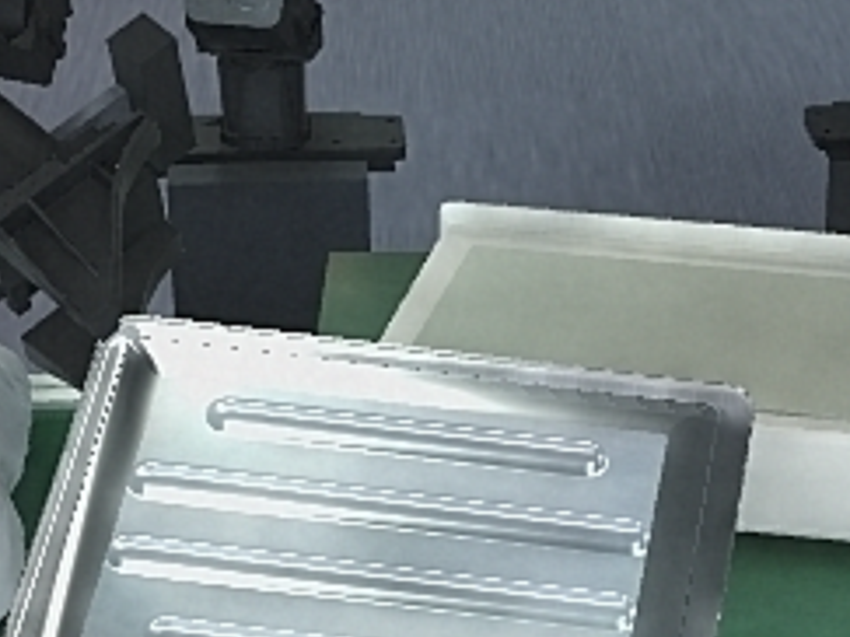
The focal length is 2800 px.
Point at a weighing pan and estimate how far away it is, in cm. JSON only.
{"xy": [365, 551], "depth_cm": 135.0}
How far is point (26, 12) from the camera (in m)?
1.462
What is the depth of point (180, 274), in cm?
198.9
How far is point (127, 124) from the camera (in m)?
1.391
